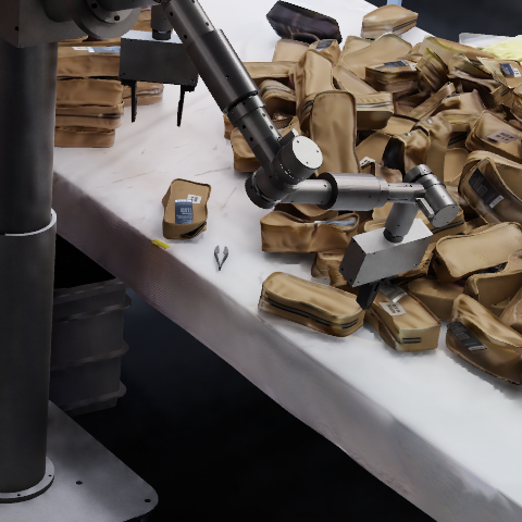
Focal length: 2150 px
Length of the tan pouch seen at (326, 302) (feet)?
0.6
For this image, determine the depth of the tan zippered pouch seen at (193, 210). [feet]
13.6
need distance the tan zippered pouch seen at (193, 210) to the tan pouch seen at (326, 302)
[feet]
1.4
